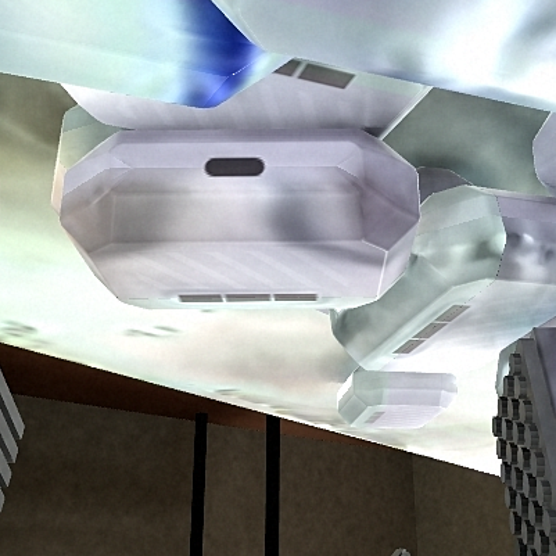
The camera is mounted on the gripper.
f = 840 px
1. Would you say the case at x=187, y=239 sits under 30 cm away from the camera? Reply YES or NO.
YES.
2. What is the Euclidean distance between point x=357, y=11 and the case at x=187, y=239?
6.2 cm.
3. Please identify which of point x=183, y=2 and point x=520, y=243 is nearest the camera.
Point x=183, y=2.
